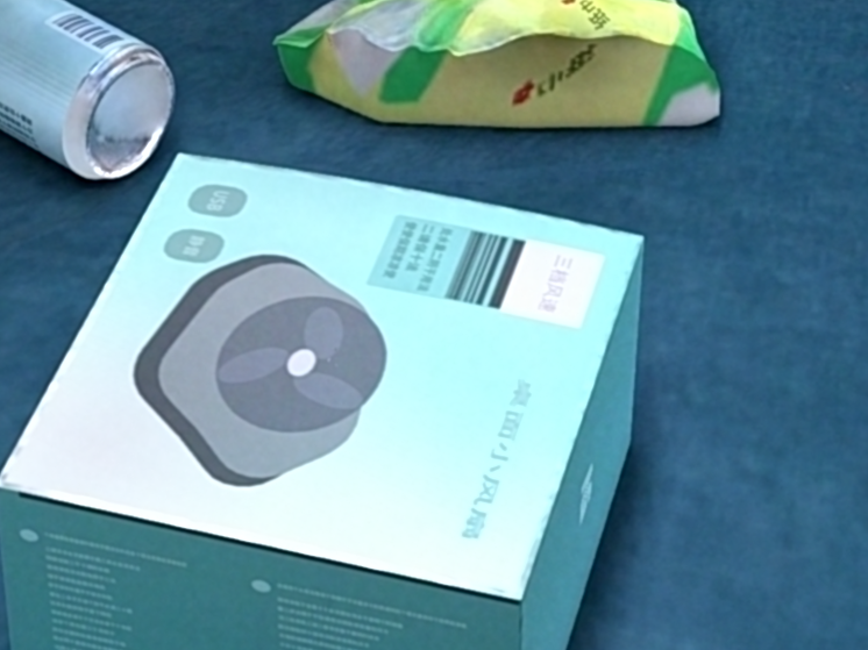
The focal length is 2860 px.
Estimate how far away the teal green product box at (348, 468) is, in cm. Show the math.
Real span ≈ 18.4 cm
Opposite edges: (40, 401), (603, 525)
Span in the image = sqrt((603 - 40)^2 + (525 - 401)^2) = 576 px
Depth = focal length * real span / span in the image = 2860 * 18.4 / 576 = 91.4 cm
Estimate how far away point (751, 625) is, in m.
0.912
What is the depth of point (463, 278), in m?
0.903
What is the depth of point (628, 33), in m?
1.091
